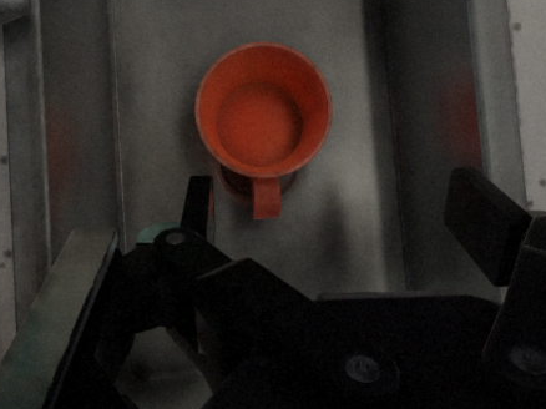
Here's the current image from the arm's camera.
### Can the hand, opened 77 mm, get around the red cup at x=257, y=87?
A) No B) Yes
B) Yes

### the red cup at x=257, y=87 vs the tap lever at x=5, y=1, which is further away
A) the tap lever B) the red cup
B) the red cup

